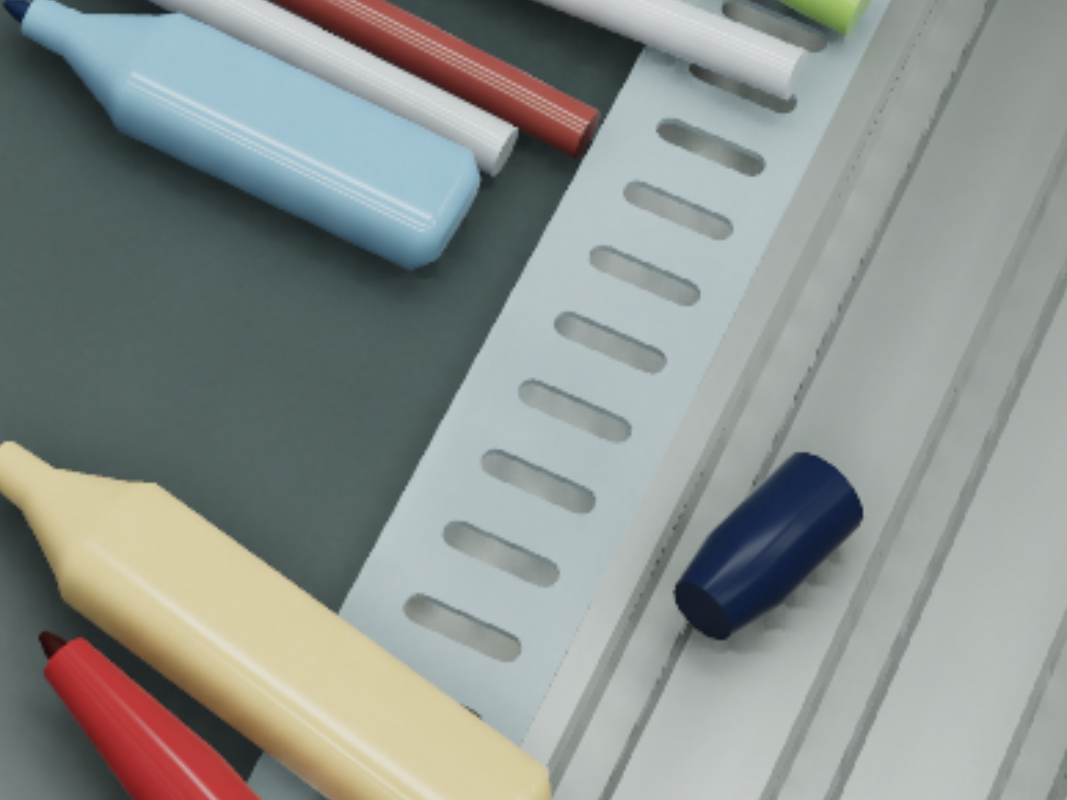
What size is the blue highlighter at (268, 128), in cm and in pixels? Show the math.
Physical size ≈ 8.4 cm
Opposite edges: (3, 3), (461, 220)
Apparent size = √((461 − 3)² + (220 − 3)²) = 507 px
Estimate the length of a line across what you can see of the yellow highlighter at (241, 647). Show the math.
Physical size ≈ 2.2 cm
Opposite edges: (201, 703), (289, 582)
Apparent size = √((289 − 201)² + (703 − 582)²) = 150 px
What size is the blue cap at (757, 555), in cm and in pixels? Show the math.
Physical size ≈ 3.2 cm
Opposite edges: (690, 623), (840, 473)
Apparent size = √((840 − 690)² + (623 − 473)²) = 212 px
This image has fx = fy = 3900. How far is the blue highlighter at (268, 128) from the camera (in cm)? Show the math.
Depth = focal length × physical size ÷ apparent size = 3900 × 8.4 ÷ 507 = 64.6 cm
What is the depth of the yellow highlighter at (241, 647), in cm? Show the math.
Depth = focal length × physical size ÷ apparent size = 3900 × 2.2 ÷ 150 = 57.2 cm
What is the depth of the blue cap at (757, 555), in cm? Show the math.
Depth = focal length × physical size ÷ apparent size = 3900 × 3.2 ÷ 212 = 58.9 cm
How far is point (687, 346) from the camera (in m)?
0.613
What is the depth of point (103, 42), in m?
0.629
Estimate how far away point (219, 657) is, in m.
0.560
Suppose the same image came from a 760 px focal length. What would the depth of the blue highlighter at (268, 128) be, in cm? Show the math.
Depth = focal length × physical size ÷ apparent size = 760 × 8.4 ÷ 507 = 12.6 cm
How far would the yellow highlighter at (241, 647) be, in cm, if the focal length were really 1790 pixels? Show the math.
Depth = focal length × physical size ÷ apparent size = 1790 × 2.2 ÷ 150 = 26.3 cm
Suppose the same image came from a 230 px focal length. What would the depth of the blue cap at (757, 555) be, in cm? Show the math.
Depth = focal length × physical size ÷ apparent size = 230 × 3.2 ÷ 212 = 3.5 cm
